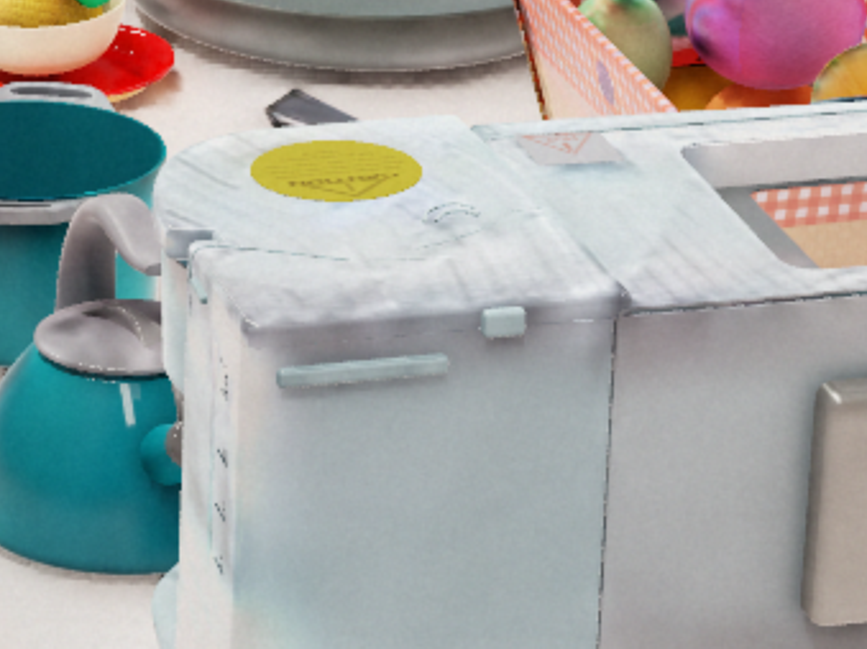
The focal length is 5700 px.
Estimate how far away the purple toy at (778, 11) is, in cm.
259.7
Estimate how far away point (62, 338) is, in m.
2.22
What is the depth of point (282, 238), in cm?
199.2
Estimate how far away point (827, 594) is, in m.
2.02
